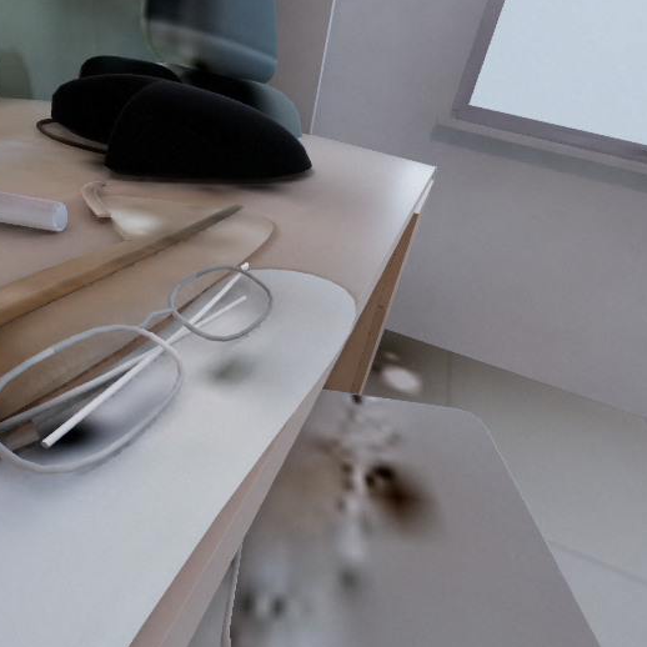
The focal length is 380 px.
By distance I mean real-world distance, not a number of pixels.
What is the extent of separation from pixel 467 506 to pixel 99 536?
50.4cm

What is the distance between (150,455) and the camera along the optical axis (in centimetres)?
10.2

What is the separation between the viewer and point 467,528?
465 millimetres

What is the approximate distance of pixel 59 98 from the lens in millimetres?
419

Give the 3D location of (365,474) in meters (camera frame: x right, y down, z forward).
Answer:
(0.054, 0.194, 0.501)

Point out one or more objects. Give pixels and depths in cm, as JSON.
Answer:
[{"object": "white tube", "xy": [56, 215], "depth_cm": 20.3}, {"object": "spectacles", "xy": [140, 362], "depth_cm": 12.9}]

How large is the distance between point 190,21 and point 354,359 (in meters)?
0.615

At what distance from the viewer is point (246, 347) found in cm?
15.1

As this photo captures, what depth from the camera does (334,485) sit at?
47.7 centimetres

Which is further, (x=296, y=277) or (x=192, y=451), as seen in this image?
(x=296, y=277)

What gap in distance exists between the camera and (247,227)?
267 millimetres

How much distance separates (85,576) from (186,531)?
0.020 meters

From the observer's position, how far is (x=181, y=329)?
14.9cm

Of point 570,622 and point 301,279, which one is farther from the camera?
point 570,622

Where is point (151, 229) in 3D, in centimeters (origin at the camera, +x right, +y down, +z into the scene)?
(-10.3, -5.6, 22.8)

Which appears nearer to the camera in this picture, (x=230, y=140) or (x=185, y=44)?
(x=230, y=140)

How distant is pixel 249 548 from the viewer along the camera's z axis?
39.3cm

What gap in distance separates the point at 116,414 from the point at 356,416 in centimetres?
50.2
